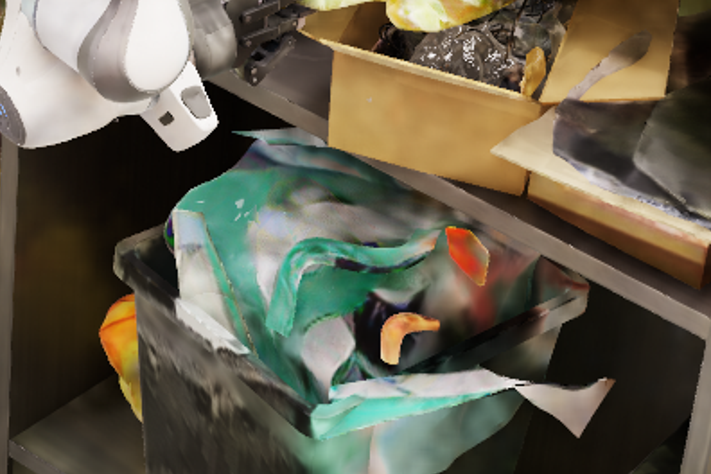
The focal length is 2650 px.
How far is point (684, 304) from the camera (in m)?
2.420
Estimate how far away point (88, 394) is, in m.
3.213
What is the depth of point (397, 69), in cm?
249.5
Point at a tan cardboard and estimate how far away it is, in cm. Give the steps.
Pixel: (562, 184)
Edges: (516, 131), (710, 280)
Apparent span = sqrt((710 - 516)^2 + (280 - 131)^2) = 245 px
True span: about 22.5 cm
Depth = focal length * true span / apparent span = 2650 * 22.5 / 245 = 243.4 cm
